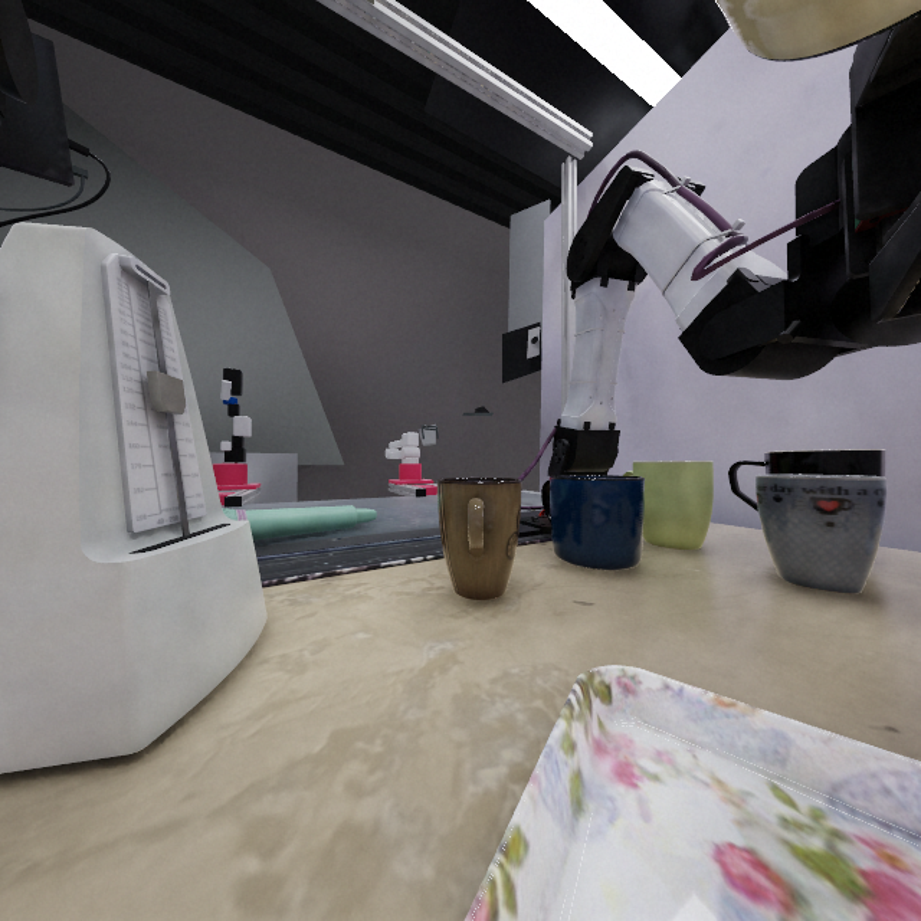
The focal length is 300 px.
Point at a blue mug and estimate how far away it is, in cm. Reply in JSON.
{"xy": [599, 534], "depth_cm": 27.3}
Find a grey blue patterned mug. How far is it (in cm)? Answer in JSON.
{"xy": [839, 524], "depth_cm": 22.1}
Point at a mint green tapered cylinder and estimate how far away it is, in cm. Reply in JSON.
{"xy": [275, 521], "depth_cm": 35.1}
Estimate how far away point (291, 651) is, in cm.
16.1
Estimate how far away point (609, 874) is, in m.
0.070
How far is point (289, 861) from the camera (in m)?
0.076
